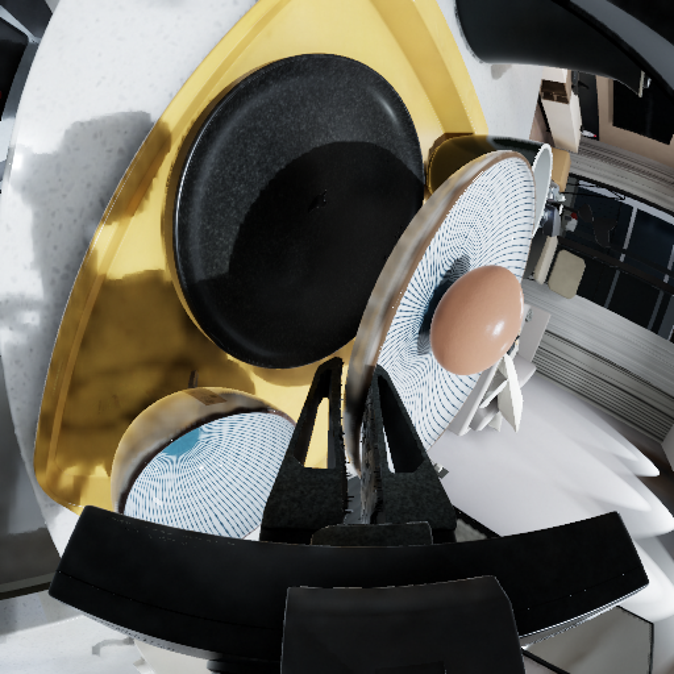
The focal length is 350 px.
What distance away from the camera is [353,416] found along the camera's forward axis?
10.6cm

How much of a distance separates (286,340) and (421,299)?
0.341ft

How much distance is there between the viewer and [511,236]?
19.5 cm

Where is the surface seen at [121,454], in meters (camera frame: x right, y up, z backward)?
(-0.096, -0.052, -0.127)

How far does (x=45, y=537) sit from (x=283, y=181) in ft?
1.487

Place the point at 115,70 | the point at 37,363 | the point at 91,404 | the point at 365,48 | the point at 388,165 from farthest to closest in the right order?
the point at 388,165
the point at 365,48
the point at 91,404
the point at 37,363
the point at 115,70

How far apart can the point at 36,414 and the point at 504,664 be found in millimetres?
205

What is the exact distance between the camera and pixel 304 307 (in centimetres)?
23.2

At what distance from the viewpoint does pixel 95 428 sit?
0.155 meters

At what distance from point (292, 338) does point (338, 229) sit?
8.0cm

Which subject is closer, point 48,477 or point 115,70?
point 115,70

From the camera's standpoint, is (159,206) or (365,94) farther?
(365,94)

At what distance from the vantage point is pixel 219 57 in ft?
0.367

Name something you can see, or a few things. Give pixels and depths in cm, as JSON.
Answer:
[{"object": "black plate", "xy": [285, 159], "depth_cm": 16.8}, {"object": "brown egg", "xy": [465, 308], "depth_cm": 14.8}]

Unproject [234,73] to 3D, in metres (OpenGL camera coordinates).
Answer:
(-0.050, 0.130, -0.130)

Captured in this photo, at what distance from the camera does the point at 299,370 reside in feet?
0.878

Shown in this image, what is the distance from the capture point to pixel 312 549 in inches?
1.75

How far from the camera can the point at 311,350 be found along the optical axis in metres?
0.244
